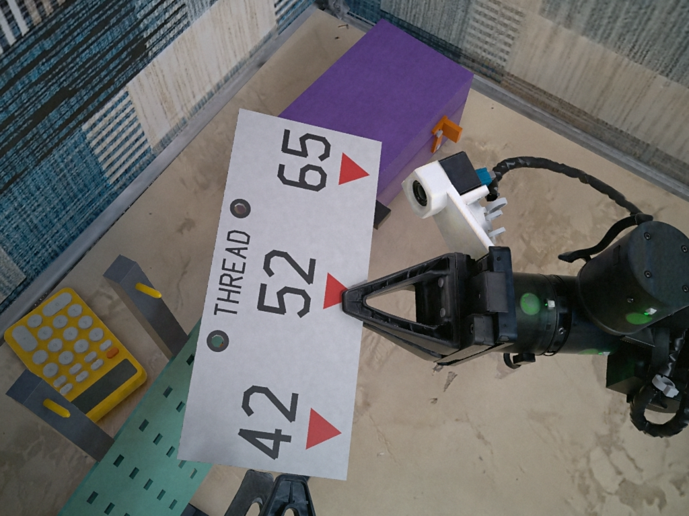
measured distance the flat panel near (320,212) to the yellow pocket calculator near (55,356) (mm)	394
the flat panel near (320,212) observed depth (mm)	504
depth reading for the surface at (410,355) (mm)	780
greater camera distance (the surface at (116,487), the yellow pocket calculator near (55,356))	yellow pocket calculator near (55,356)
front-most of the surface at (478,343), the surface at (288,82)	surface at (478,343)
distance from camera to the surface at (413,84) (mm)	820
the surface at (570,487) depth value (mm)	725
